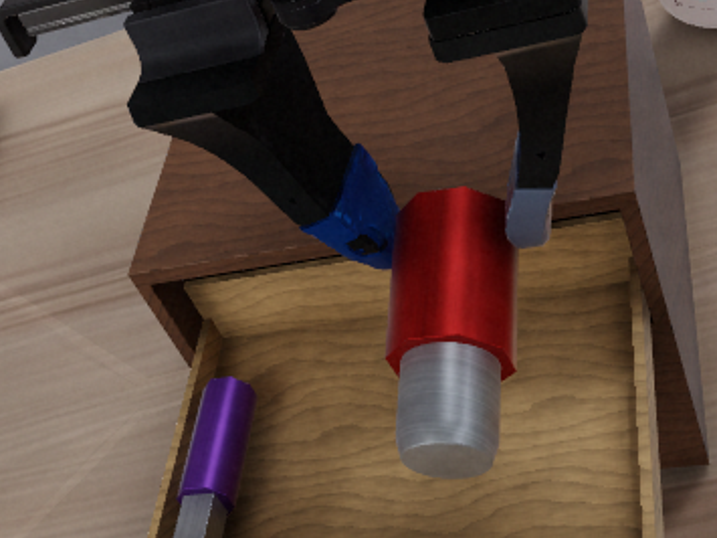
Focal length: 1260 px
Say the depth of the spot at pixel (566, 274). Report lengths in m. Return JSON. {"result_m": 0.379}
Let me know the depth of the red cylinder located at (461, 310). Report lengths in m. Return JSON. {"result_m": 0.283}
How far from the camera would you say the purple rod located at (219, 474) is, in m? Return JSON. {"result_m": 0.361}
